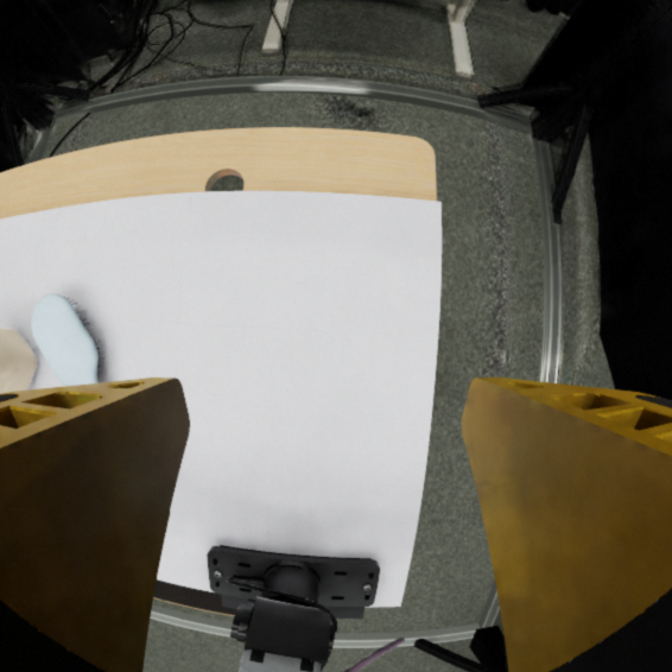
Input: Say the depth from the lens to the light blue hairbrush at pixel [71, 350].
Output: 0.312 meters
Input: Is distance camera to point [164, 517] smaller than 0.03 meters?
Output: No
